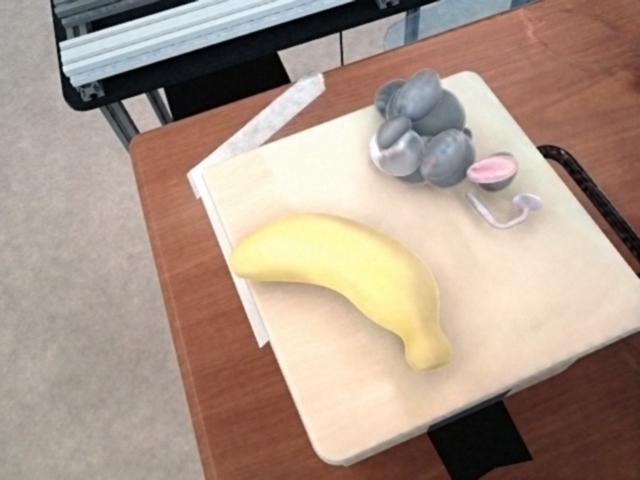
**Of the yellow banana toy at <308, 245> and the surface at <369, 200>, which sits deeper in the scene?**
The surface at <369, 200> is farther.

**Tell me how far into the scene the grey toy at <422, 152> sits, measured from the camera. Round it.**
It's about 22 centimetres away.

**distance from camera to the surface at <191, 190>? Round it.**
It's 38 centimetres away.

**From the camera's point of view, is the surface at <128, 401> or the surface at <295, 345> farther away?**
The surface at <128, 401> sits farther back.

